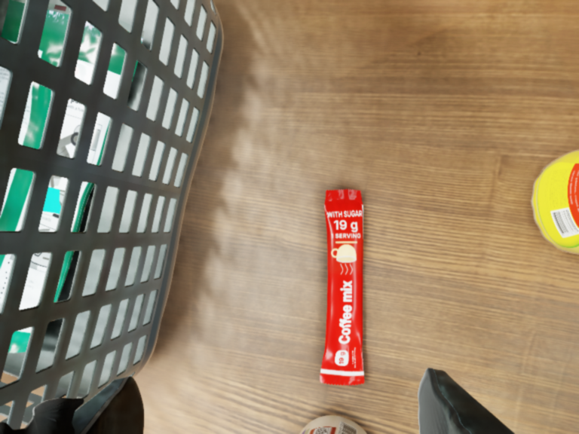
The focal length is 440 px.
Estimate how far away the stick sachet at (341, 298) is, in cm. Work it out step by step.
Physical span ≈ 15.6 cm
Endpoints: (341, 189), (341, 385)
Span in the image = 385 - 189 = 196 px
Distance from the camera = focal length × physical span / span in the image = 440 × 15.6 / 196 = 35.0 cm
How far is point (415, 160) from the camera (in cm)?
35.1
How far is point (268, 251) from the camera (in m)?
0.374
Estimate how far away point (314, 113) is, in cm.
37.2
